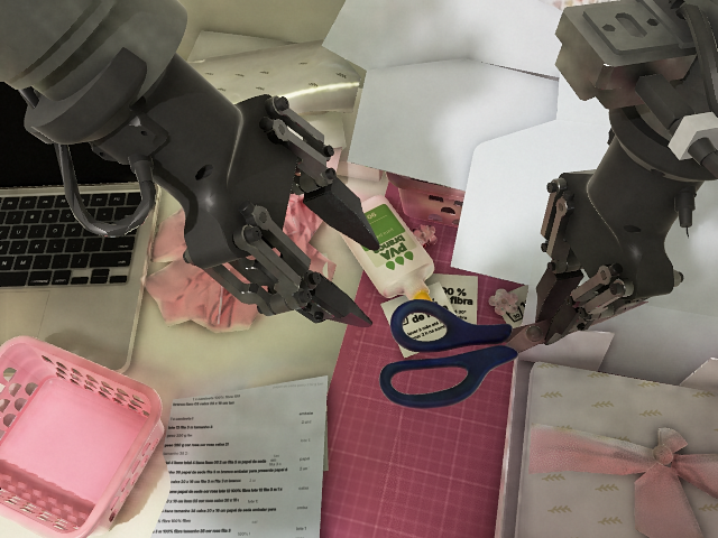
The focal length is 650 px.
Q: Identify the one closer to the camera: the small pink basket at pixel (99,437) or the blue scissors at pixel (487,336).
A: The blue scissors
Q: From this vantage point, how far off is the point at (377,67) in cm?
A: Roughly 61 centimetres
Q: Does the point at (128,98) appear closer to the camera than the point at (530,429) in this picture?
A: Yep
